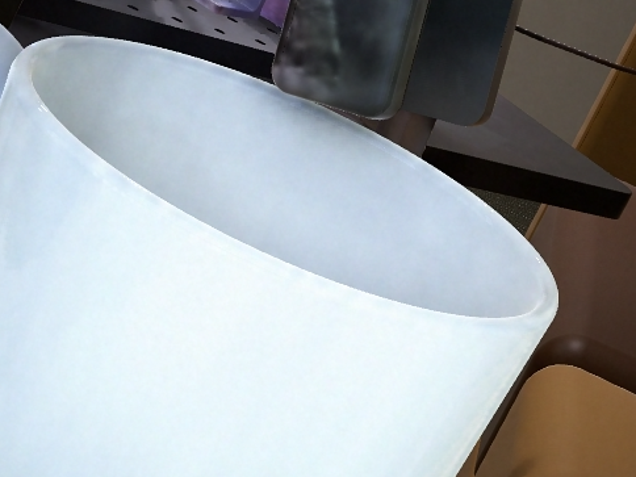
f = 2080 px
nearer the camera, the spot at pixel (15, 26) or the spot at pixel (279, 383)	spot at pixel (279, 383)
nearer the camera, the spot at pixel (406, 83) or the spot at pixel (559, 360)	spot at pixel (406, 83)
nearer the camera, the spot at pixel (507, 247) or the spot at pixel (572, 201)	spot at pixel (507, 247)
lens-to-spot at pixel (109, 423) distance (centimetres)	29.3
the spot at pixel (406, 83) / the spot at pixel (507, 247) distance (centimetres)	3.2
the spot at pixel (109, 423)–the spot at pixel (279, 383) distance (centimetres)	2.5
